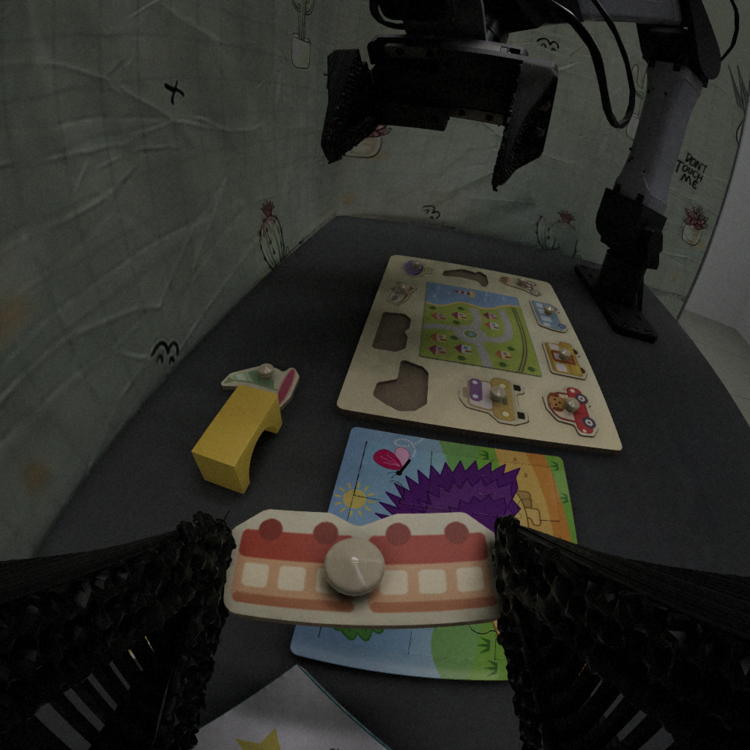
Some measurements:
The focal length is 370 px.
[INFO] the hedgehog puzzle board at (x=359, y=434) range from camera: 231 millimetres
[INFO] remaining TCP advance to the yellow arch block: 124 millimetres
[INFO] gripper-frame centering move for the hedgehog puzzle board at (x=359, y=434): left 7 millimetres and down 30 millimetres
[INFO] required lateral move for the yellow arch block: left
